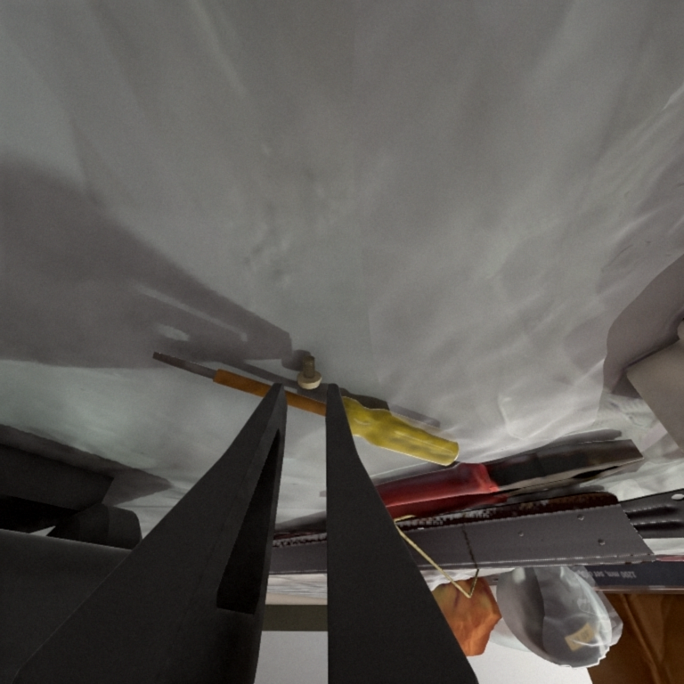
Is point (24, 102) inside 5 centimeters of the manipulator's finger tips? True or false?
False
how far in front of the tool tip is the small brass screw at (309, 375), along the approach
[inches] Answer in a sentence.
The fingertips would draw even with the small brass screw at (309, 375) after a forward move of 0.4 inches.
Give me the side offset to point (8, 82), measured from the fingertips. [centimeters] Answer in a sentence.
The sideways correction needed to align the end effector with point (8, 82) is 5.6 centimeters to the left.
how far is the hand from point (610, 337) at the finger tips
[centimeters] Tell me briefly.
Right now, point (610, 337) is 11.6 centimeters from the gripper tips.
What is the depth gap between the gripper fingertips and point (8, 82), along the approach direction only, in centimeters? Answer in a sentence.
Along the tool axis, point (8, 82) sits beyond the tool tip by 1.8 centimeters.
